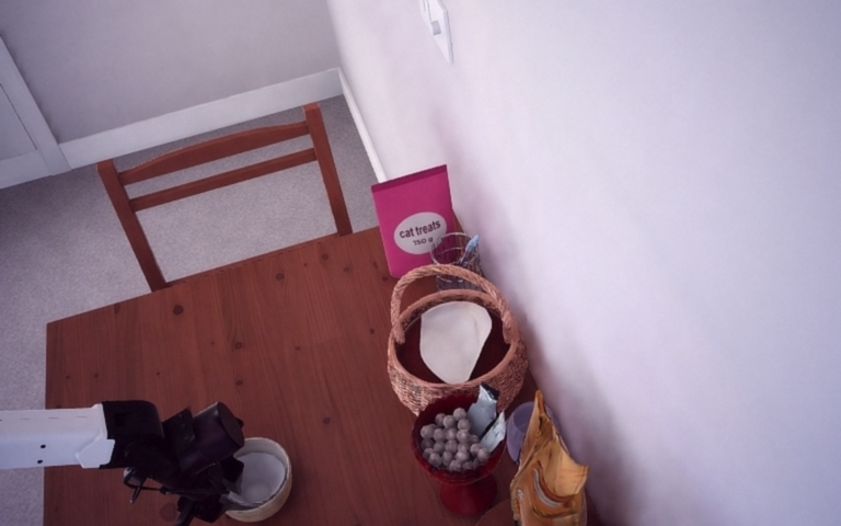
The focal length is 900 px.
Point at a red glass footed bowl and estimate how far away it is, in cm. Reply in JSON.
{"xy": [464, 493], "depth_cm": 121.2}
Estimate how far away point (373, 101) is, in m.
2.441
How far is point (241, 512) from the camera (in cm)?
118.9
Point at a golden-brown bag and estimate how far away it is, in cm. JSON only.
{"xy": [545, 456], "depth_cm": 98.9}
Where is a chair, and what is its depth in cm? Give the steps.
Position in the image: (251, 140)
Endpoints: (122, 227), (335, 168)
Apparent size = √((335 − 122)² + (227 − 168)²) = 221 px
True size ≈ 40.7 cm
Distance = focal length × true size / apparent size = 900 × 40.7 / 221 = 165.7 cm
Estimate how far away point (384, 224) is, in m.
1.451
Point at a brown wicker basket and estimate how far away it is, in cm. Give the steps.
Position in the image: (395, 379)
Endpoints: (388, 341), (522, 336)
Apparent size = √((522 − 388)² + (341 − 336)²) = 134 px
True size ≈ 19.0 cm
Distance = focal length × true size / apparent size = 900 × 19.0 / 134 = 127.6 cm
